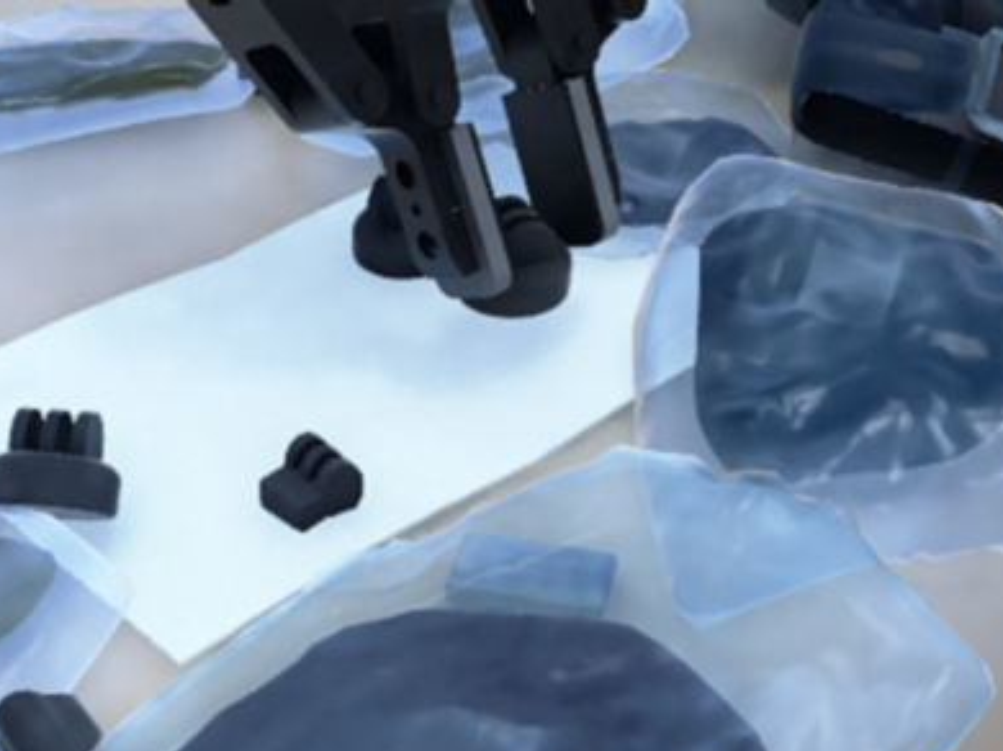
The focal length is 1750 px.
From the image, the width of the small black mount located at x=294, y=484 is estimated at 1.7 centimetres.
The range from the camera to the small black mount located at x=294, y=484 is 37.1 centimetres.
As the crow flies, the small black mount located at x=294, y=484 to the round black knob located at x=32, y=464 is 5.5 centimetres.
The distance between the lens and the round black knob located at x=32, y=464 is 34.7 centimetres.
